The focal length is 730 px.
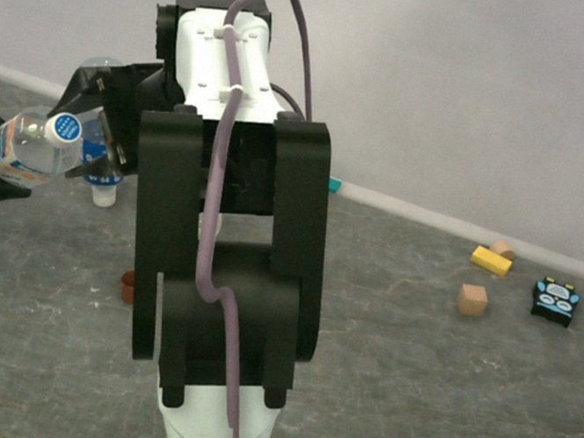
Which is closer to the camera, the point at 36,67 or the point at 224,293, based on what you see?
the point at 224,293

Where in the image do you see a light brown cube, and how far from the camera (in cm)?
[475, 307], 92.5 cm

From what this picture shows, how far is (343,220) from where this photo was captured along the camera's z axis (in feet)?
3.461

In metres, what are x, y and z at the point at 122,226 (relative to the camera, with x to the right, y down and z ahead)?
(-0.229, 0.011, 0.976)

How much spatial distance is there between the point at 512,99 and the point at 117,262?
0.560 m

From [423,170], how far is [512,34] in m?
0.240

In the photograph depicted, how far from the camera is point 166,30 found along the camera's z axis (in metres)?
0.527

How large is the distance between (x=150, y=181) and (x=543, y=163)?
78.7 centimetres

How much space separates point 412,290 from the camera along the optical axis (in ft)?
3.143

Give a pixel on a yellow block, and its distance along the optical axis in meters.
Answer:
(490, 260), 1.010 meters

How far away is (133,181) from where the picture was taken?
1.058 m

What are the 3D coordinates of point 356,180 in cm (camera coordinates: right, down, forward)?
(10.1, -6.0, 113.3)

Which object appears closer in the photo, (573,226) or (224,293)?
(224,293)

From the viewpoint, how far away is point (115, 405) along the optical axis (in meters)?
0.754

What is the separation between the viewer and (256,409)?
366mm

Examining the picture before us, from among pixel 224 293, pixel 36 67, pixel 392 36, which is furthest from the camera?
pixel 36 67

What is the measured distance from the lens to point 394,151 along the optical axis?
1080mm

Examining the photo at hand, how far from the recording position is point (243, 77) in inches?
15.97

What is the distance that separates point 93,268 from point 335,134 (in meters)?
0.416

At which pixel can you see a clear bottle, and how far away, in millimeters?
[6, 158], 726 millimeters
